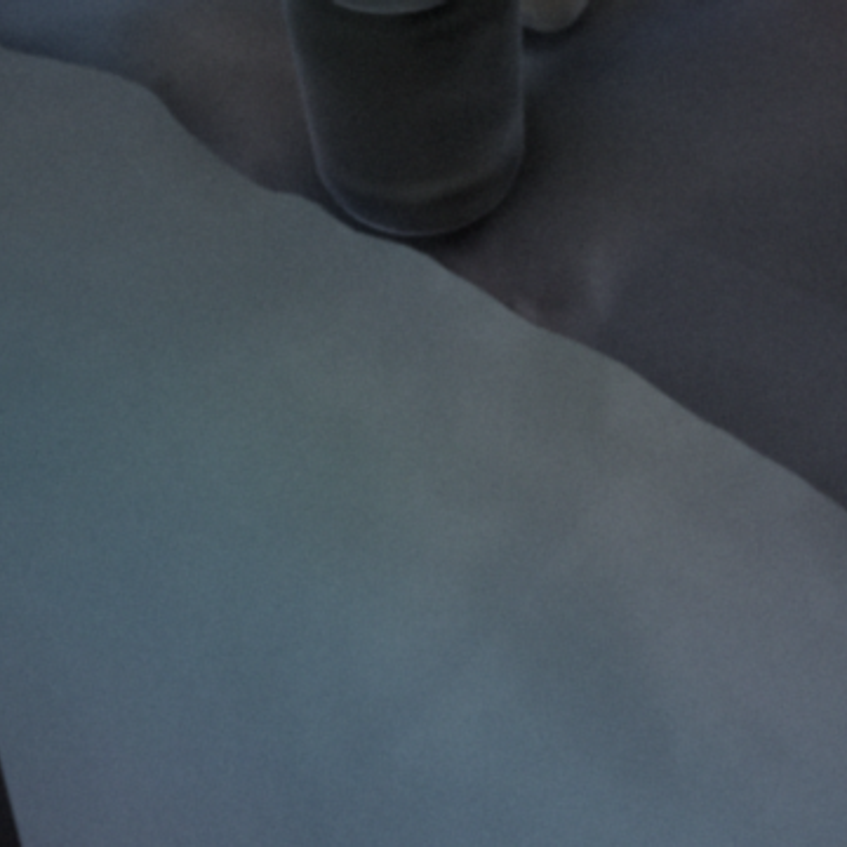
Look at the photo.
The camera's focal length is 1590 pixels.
Input: Would a 10 centimetres advance of the TCP along its approach vector fall short of the shaker at x=396, y=151? (yes/no)
Output: Yes.
Input: Which would be closer to the fingertips, the point at x=12, y=219 or the point at x=219, y=518?
Output: The point at x=219, y=518.
Input: Quick one: is the shaker at x=396, y=151 leftward of the tool tip? (yes/no)
Output: Yes.
